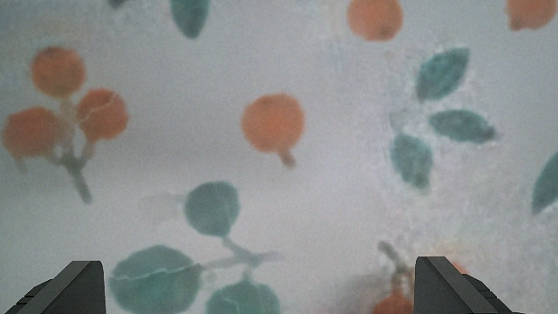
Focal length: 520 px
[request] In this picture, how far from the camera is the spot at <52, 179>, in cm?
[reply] 21.5 centimetres
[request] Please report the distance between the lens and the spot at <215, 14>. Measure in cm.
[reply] 21.3 centimetres
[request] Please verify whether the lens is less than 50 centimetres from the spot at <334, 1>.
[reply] yes
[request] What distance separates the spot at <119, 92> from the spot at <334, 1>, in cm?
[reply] 9.6 centimetres
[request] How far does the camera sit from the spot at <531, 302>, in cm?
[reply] 22.8 centimetres
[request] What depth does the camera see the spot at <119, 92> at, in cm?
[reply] 21.3 centimetres
